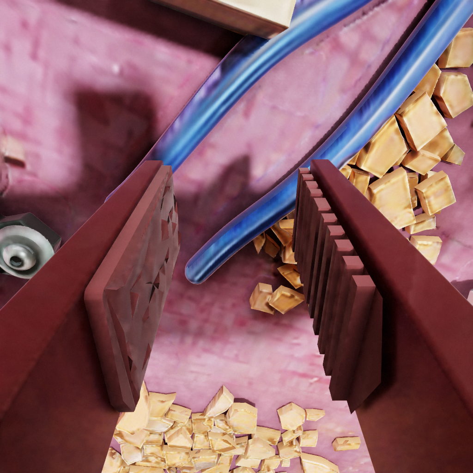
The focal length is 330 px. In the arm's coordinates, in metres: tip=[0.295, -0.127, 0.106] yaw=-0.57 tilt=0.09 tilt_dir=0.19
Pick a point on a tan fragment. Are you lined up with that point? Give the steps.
Tan fragment: pixel (458, 157)
Where the gripper would land: (227, 153)
Error right in the picture ≈ 0.088 m
Error up in the picture ≈ -0.002 m
Picture right, in the arm's axes = (cos(yaw), sin(yaw)) = (cos(-0.57), sin(-0.57)) = (0.842, -0.540)
Picture up, in the arm's axes = (-sin(yaw), cos(yaw)) = (0.540, 0.842)
Move = error right * picture right + error up * picture up = 0.088 * (0.842, -0.540) + (-0.002) * (0.540, 0.842) = (0.073, -0.049) m
Goal = tip + move = (0.295, -0.127) + (0.073, -0.049) = (0.368, -0.176) m
Distance to move = sqrt(0.073^2 + (-0.049)^2) = 0.088 m
Lined up (within 0.02 m)? 0.088 >= 0.02, so no
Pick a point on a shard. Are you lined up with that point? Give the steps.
Shard: pixel (306, 440)
Where the gripper would land: (227, 153)
Error right in the picture ≈ 0.044 m
Error up in the picture ≈ -0.172 m
Picture right, in the arm's axes = (cos(yaw), sin(yaw)) = (cos(-0.57), sin(-0.57)) = (0.842, -0.540)
Picture up, in the arm's axes = (-sin(yaw), cos(yaw)) = (0.540, 0.842)
Move = error right * picture right + error up * picture up = 0.044 * (0.842, -0.540) + (-0.172) * (0.540, 0.842) = (-0.056, -0.169) m
Goal = tip + move = (0.295, -0.127) + (-0.056, -0.169) = (0.239, -0.296) m
Distance to move = sqrt((-0.056)^2 + (-0.169)^2) = 0.178 m
Lined up (within 0.02 m)? 0.178 >= 0.02, so no
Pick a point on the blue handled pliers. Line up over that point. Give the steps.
Blue handled pliers: pixel (361, 120)
Where the gripper would land: (227, 153)
Error right in the picture ≈ 0.044 m
Error up in the picture ≈ 0.013 m
Picture right, in the arm's axes = (cos(yaw), sin(yaw)) = (cos(-0.57), sin(-0.57)) = (0.842, -0.540)
Picture up, in the arm's axes = (-sin(yaw), cos(yaw)) = (0.540, 0.842)
Move = error right * picture right + error up * picture up = 0.044 * (0.842, -0.540) + 0.013 * (0.540, 0.842) = (0.044, -0.013) m
Goal = tip + move = (0.295, -0.127) + (0.044, -0.013) = (0.339, -0.140) m
Distance to move = sqrt(0.044^2 + (-0.013)^2) = 0.046 m
Lined up before the move (within 0.02 m)? 0.046 >= 0.02, so no
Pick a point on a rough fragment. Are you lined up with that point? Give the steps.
Rough fragment: pixel (204, 427)
Where the gripper would land: (227, 153)
Error right in the picture ≈ -0.017 m
Error up in the picture ≈ -0.153 m
Picture right, in the arm's axes = (cos(yaw), sin(yaw)) = (cos(-0.57), sin(-0.57)) = (0.842, -0.540)
Picture up, in the arm's axes = (-sin(yaw), cos(yaw)) = (0.540, 0.842)
Move = error right * picture right + error up * picture up = -0.017 * (0.842, -0.540) + (-0.153) * (0.540, 0.842) = (-0.097, -0.120) m
Goal = tip + move = (0.295, -0.127) + (-0.097, -0.120) = (0.198, -0.247) m
Distance to move = sqrt((-0.097)^2 + (-0.120)^2) = 0.154 m
Lined up (within 0.02 m)? 0.154 >= 0.02, so no
